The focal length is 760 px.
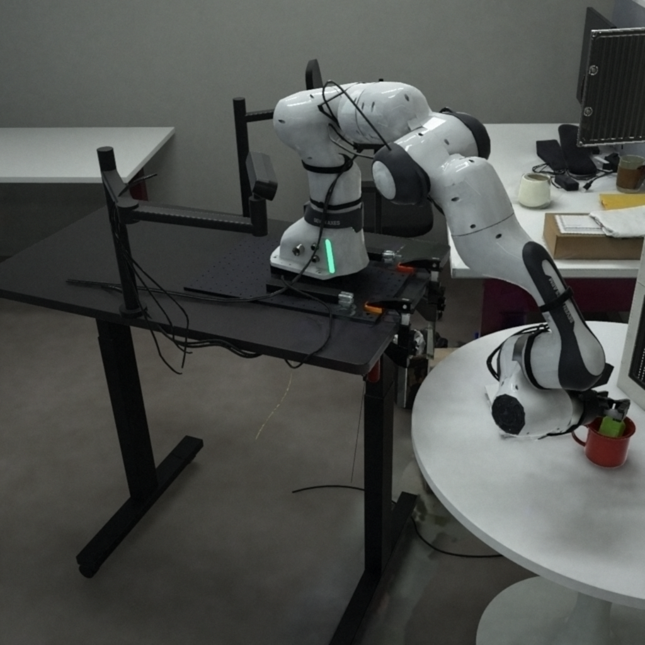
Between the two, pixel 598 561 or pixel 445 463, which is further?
pixel 445 463

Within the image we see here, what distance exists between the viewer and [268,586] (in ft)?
7.248

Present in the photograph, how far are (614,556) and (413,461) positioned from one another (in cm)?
137.7

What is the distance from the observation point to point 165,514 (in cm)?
247.9

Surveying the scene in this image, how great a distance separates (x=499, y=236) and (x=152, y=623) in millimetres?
1512

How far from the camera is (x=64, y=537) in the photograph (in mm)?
2404

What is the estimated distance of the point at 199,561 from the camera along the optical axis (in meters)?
2.300

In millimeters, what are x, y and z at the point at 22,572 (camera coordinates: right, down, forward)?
(-897, 748, 2286)

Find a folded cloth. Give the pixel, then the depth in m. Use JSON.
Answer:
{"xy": [612, 220], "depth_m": 2.302}

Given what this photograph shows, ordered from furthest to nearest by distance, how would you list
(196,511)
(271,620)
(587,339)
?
1. (196,511)
2. (271,620)
3. (587,339)

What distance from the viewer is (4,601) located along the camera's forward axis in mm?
2192

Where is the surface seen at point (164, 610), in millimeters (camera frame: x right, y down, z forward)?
(-444, 811, 2147)

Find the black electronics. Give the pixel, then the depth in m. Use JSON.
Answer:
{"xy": [577, 158], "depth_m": 3.045}

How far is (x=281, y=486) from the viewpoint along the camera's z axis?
8.452 ft

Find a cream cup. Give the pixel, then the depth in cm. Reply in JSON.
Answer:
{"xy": [538, 188], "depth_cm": 262.3}

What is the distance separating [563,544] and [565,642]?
0.738m

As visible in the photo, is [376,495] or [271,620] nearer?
[376,495]

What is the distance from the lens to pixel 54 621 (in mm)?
2128

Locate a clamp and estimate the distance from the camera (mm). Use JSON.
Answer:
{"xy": [404, 346], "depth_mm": 1619}

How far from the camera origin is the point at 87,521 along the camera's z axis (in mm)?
2463

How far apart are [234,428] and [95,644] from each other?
973 millimetres
